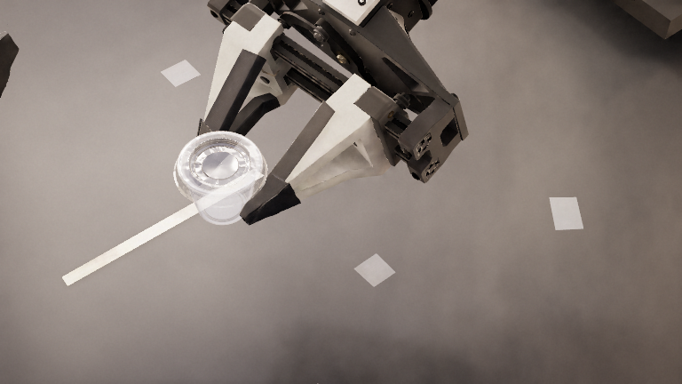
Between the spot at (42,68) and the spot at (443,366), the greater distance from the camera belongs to the spot at (42,68).
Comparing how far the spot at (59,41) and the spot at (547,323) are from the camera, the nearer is the spot at (547,323).
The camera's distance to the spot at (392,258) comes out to 76.2 cm.
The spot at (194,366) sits 70.7 cm from the camera.
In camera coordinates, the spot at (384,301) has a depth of 74.1 cm.
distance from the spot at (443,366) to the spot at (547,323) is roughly 7.3 cm
